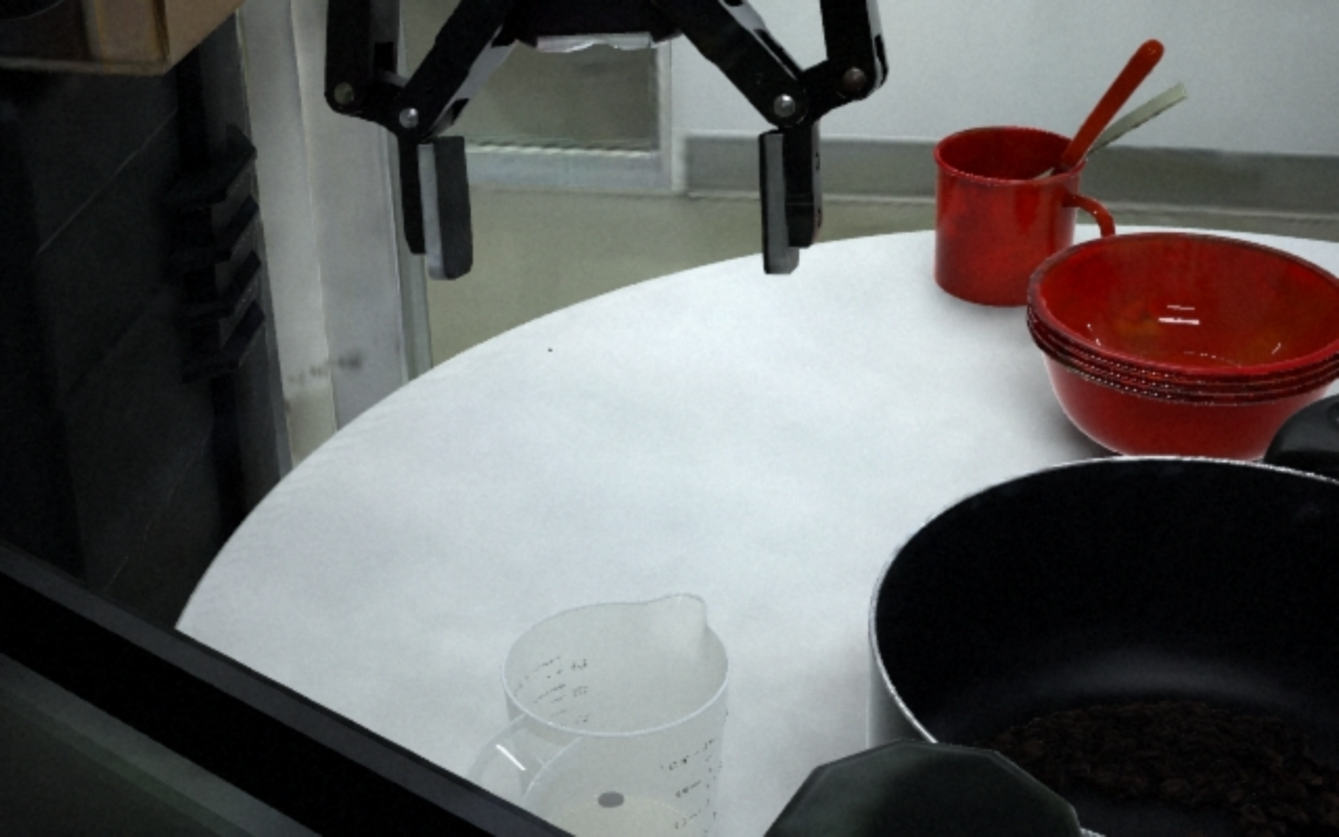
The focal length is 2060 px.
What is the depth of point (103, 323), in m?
1.083
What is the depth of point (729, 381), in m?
1.102
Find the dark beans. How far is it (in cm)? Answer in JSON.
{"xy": [1245, 785], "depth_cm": 78.9}
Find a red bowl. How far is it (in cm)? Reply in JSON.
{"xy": [1166, 302], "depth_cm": 108.9}
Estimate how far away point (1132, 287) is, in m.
1.087
